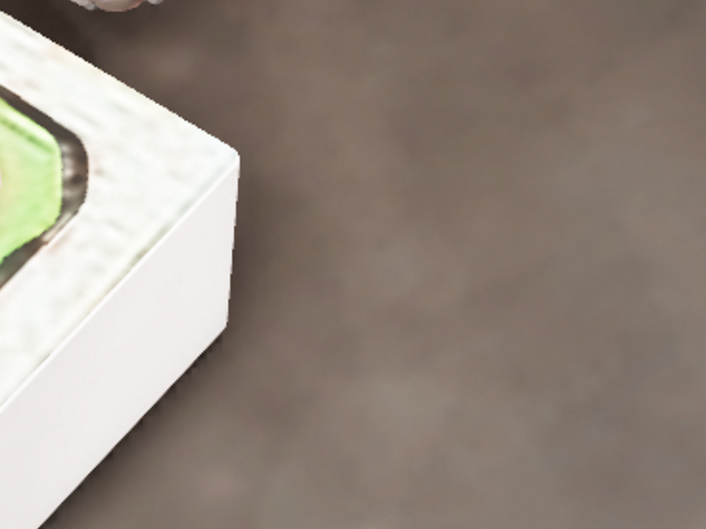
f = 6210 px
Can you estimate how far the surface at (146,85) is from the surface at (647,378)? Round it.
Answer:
Around 5 cm.
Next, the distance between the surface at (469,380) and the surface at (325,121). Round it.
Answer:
Around 3 cm.
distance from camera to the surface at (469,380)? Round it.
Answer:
Around 48 cm.
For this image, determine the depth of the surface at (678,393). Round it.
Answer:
Around 48 cm.
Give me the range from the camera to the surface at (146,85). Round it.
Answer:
Around 50 cm.
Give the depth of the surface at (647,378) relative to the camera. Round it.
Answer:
Around 48 cm.
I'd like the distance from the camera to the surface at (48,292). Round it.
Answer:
Around 45 cm.
